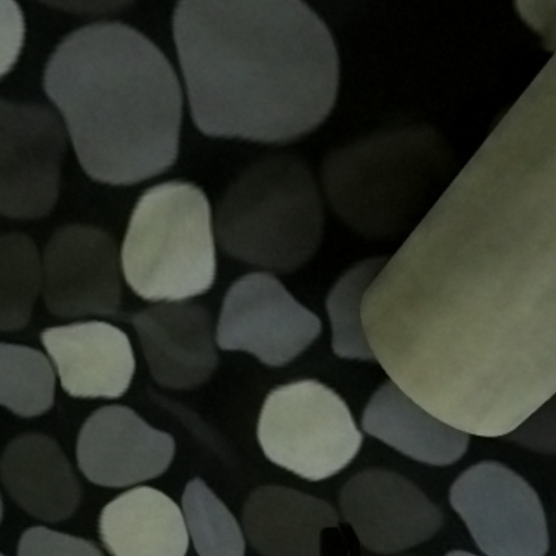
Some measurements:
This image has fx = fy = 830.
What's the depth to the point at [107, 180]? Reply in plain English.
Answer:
It's 290 millimetres away.
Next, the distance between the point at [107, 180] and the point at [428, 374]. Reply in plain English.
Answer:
The distance is about 134 millimetres.
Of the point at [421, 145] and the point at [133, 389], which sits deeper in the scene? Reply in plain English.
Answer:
Probably the point at [133, 389].
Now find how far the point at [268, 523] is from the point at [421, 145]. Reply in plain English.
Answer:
They're about 170 millimetres apart.
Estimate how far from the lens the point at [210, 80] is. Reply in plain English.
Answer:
The point at [210, 80] sits about 263 millimetres away.
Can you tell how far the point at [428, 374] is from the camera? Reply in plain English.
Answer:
Roughly 221 millimetres from the viewpoint.
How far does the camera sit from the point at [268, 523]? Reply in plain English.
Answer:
Somewhere near 332 millimetres.
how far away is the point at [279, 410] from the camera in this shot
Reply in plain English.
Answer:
It's roughly 300 millimetres from the lens.
